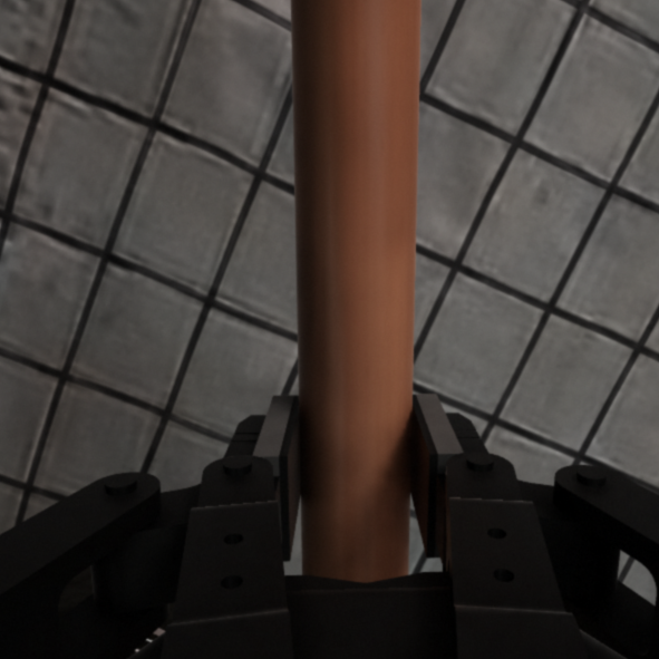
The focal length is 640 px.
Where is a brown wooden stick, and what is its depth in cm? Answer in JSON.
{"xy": [367, 129], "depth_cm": 12.2}
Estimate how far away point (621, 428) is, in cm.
24.9
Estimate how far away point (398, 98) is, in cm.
12.4
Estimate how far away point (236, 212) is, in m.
0.224
